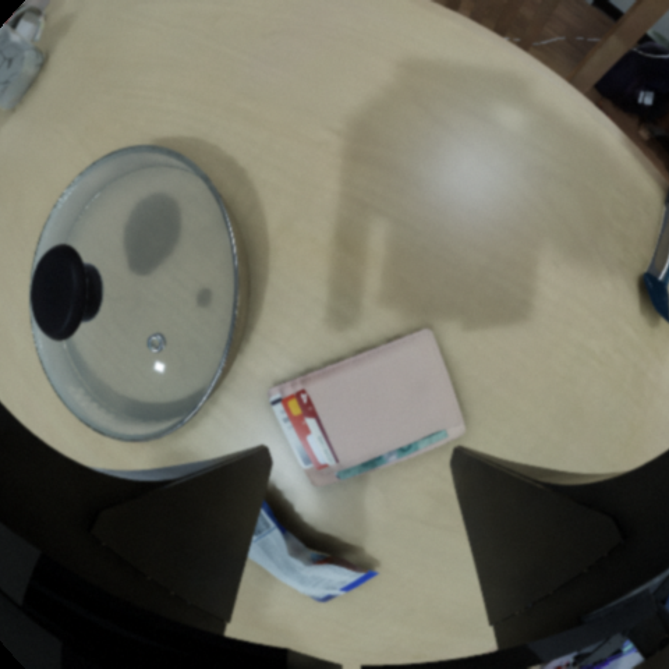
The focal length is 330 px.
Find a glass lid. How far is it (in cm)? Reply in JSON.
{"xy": [105, 344], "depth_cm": 15.3}
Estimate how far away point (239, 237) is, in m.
0.189
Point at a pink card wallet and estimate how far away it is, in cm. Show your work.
Location: (392, 414)
Endpoints: (288, 442), (450, 380)
Size in pixels = sqrt((450 - 288)^2 + (442 - 380)^2) = 173 px
Actual size ≈ 11.2 cm
Depth = focal length * actual size / size in pixels = 330 * 11.2 / 173 = 21.4 cm
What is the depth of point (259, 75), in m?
0.187
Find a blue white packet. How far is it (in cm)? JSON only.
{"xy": [315, 573], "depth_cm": 19.9}
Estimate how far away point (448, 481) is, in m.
0.218
